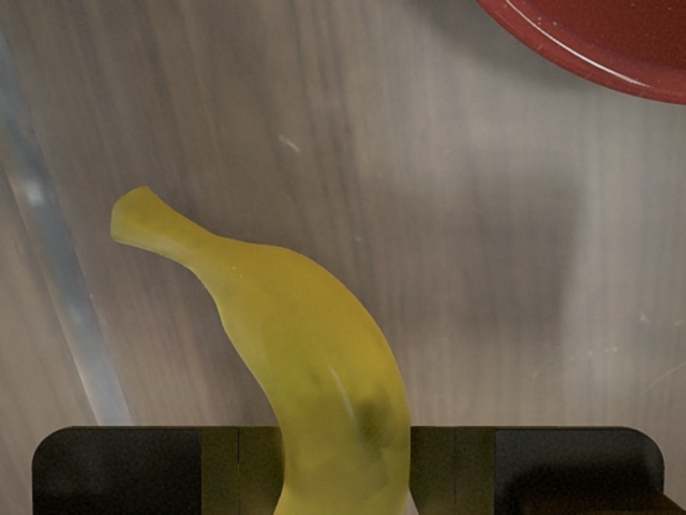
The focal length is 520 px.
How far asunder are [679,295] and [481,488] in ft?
0.45

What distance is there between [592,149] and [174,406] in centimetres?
19.9

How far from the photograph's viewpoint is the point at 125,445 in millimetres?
88

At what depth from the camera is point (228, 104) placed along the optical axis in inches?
7.18

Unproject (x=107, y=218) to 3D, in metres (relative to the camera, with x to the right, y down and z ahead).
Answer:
(-0.092, -0.015, 0.204)

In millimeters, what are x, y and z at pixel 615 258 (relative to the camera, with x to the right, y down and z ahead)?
(97, 0, 185)

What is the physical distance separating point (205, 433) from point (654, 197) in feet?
0.54

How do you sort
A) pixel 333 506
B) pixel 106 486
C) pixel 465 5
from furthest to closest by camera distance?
pixel 465 5 → pixel 333 506 → pixel 106 486

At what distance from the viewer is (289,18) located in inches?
6.69

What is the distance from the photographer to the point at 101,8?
17.6 cm

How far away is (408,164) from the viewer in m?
0.18

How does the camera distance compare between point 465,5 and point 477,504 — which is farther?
point 465,5

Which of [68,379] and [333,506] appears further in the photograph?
[68,379]

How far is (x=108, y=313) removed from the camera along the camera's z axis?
22.1 cm

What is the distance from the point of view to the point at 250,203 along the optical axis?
195mm

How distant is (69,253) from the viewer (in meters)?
0.21

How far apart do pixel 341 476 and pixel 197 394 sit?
4.68 inches
